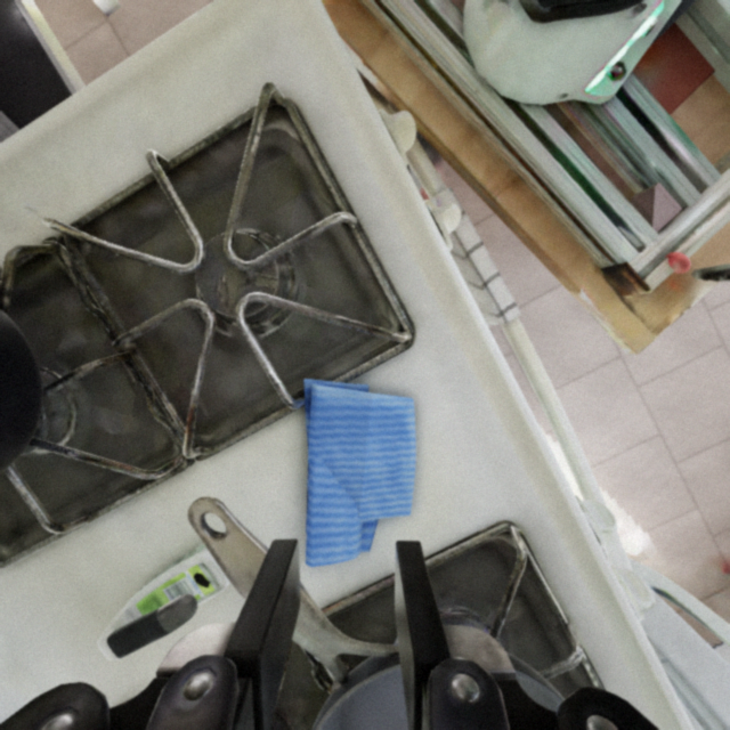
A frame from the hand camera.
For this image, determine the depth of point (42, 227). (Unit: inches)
11.6
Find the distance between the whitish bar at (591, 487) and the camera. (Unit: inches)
17.5
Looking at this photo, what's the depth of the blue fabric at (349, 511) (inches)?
11.6
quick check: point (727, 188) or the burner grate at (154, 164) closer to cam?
burner grate at (154, 164)
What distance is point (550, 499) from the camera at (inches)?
11.7
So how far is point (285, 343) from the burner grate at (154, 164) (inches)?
6.2
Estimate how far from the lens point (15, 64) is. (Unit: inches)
17.0
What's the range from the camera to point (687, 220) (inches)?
13.5
